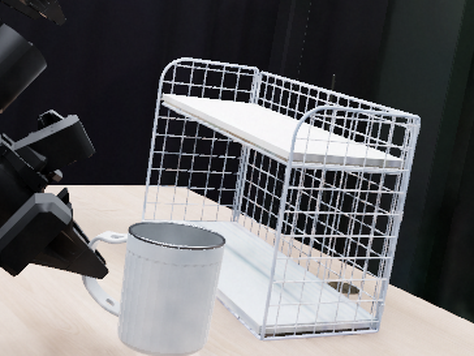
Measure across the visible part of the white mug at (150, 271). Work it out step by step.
Actual span ≈ 12.1 cm
Edges: (136, 351), (160, 220)
Span in the image = √((160 − 136)² + (351 − 220)²) = 133 px
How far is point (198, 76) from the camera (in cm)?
259.4
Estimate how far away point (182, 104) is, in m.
1.044
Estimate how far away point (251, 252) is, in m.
1.074
